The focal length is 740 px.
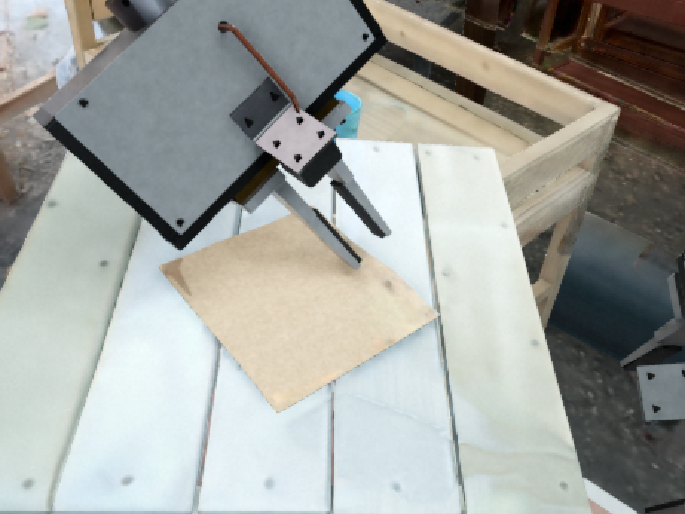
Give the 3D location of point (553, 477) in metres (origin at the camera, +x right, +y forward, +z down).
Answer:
(0.103, 0.352, 0.108)

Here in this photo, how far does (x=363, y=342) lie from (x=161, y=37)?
0.183 metres

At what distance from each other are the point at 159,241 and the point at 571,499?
11.13 inches

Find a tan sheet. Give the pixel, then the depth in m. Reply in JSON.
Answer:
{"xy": [330, 312], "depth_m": 0.417}

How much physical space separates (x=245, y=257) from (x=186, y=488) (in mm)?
155

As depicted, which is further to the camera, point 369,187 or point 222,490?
point 369,187

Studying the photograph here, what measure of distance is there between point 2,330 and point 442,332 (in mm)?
238

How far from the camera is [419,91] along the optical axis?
1.267 metres

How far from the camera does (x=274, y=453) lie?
1.164ft

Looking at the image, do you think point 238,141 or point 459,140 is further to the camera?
point 459,140

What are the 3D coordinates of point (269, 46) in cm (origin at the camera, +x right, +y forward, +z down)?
(-3.4, 36.1, -10.0)

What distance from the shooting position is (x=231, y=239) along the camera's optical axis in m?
0.465

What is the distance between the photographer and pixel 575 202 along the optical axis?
111.0cm

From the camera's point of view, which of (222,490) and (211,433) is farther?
(211,433)

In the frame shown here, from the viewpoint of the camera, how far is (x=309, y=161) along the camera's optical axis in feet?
1.146

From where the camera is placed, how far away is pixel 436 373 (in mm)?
397

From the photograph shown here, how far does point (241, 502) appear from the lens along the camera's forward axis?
0.335 m

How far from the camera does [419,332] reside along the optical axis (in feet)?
1.377
